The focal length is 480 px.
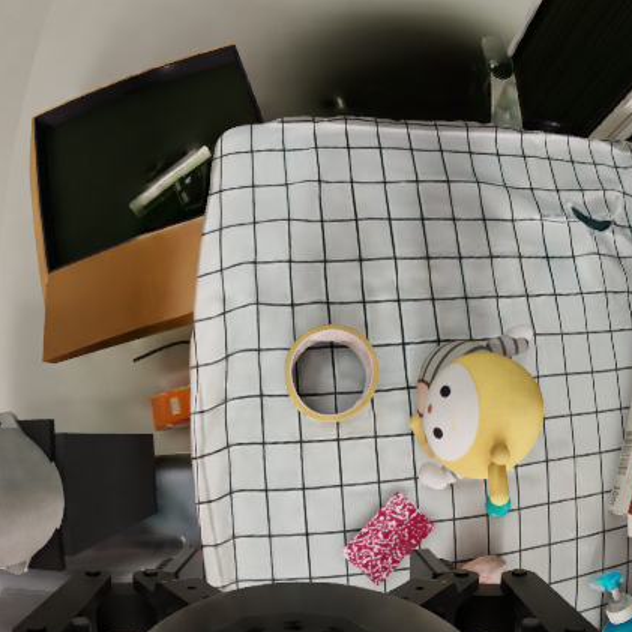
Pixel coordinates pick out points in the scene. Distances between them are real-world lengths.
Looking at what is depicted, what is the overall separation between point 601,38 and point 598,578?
3.311 ft

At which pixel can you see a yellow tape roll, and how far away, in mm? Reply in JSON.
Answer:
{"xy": [359, 341], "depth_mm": 444}

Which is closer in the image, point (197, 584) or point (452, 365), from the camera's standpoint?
point (197, 584)

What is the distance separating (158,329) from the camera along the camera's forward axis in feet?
2.63

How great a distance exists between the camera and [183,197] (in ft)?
2.87

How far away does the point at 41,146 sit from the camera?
897 millimetres

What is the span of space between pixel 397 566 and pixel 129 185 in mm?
833

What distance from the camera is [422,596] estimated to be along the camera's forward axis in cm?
10.6

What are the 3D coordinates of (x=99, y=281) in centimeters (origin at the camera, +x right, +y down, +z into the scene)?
(-38.2, -6.6, 79.8)

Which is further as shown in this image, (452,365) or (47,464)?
(47,464)

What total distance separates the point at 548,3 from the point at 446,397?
126.8cm

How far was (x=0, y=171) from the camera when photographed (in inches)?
49.66

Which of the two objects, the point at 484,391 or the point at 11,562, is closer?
the point at 484,391

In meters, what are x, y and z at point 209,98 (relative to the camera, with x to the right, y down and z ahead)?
(-0.225, -0.472, 0.955)

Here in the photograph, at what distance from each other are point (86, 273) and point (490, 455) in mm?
739

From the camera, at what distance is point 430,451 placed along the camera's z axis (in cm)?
44.3

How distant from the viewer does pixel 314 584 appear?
0.216 ft

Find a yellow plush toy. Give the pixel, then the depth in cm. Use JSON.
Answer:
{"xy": [488, 394], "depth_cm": 34.1}

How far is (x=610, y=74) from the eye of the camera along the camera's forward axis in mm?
775
